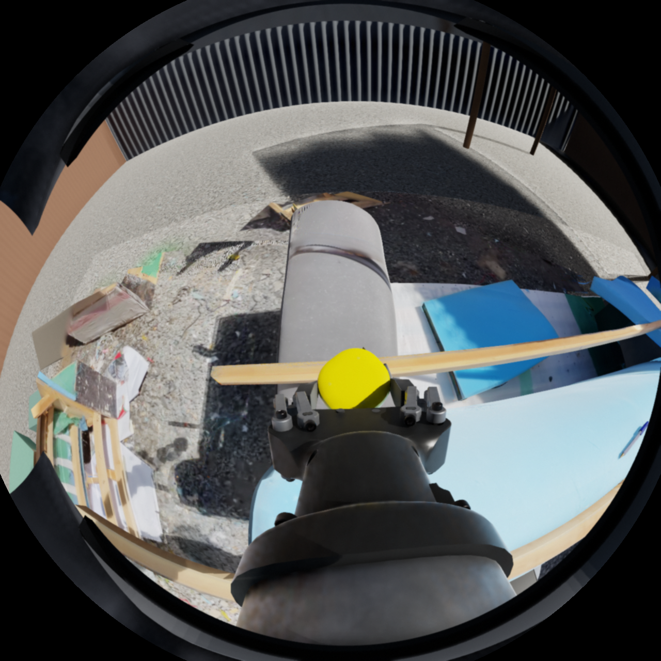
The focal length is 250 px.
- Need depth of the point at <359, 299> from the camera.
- ~20.4 in
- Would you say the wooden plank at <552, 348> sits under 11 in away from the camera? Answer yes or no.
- No
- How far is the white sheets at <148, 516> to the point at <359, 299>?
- ~53.1 in
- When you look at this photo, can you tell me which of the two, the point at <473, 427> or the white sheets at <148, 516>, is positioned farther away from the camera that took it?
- The white sheets at <148, 516>
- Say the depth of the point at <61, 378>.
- ~29.2 in
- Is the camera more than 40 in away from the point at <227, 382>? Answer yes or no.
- No
